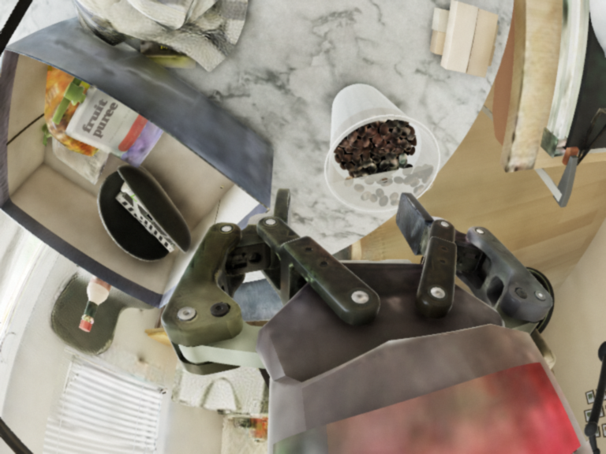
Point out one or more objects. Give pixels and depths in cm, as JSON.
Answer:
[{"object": "wooden block", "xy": [485, 23], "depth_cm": 18.3}, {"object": "translucent plastic cup", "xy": [421, 170], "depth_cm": 21.6}]

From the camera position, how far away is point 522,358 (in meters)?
0.036

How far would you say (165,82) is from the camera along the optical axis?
231mm

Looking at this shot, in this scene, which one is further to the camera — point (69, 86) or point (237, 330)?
point (69, 86)

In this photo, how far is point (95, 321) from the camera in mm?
1267

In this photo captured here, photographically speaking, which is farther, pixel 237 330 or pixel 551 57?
pixel 551 57

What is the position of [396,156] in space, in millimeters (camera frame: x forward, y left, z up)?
(248, -88, 66)

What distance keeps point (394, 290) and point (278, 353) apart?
0.044 m

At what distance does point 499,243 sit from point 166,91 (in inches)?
11.13

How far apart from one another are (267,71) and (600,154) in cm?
63.7

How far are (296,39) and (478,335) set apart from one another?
29.0 centimetres

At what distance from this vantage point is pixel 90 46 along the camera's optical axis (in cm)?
17.2

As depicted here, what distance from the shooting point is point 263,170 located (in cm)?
28.2

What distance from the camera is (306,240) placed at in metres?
0.101

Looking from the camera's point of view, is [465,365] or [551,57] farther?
[551,57]

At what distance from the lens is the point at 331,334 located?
72mm

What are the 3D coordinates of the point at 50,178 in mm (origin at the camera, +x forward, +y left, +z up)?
(323, 414, 79)

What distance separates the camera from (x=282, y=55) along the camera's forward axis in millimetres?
252
